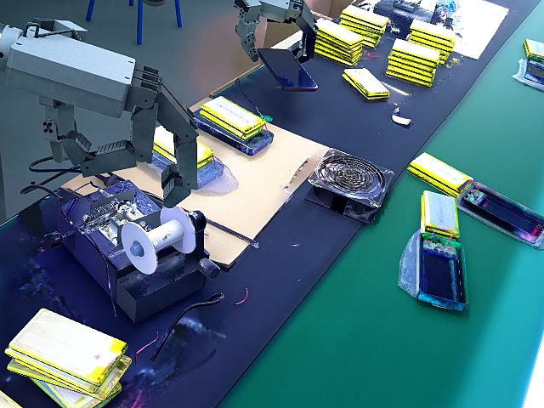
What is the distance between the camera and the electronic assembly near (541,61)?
177.3 cm

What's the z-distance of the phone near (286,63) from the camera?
129.4 cm

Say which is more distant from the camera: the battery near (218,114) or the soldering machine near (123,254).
the battery

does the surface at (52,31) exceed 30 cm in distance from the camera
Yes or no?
yes

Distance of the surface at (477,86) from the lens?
160.1 cm

